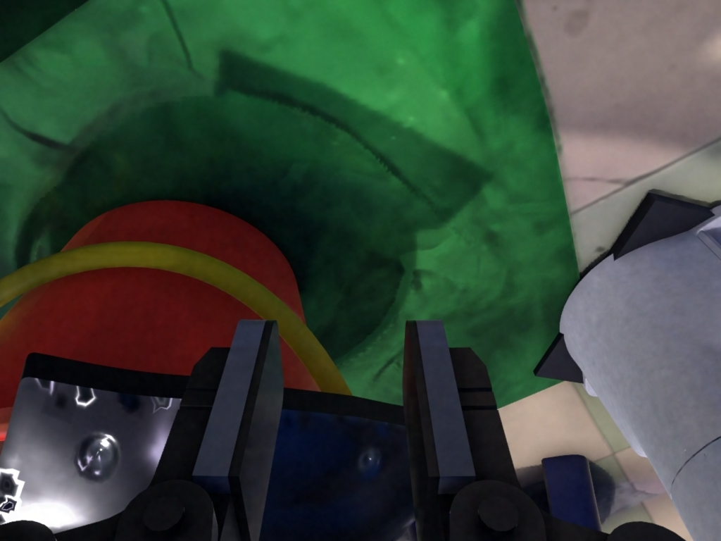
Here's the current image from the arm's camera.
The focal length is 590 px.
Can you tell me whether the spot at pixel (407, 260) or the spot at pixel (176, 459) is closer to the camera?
the spot at pixel (176, 459)

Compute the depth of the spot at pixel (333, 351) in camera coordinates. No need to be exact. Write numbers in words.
forty-five centimetres

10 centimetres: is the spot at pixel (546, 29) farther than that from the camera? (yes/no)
yes

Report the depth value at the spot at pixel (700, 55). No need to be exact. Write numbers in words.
thirty-four centimetres

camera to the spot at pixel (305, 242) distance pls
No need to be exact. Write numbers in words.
thirty-nine centimetres

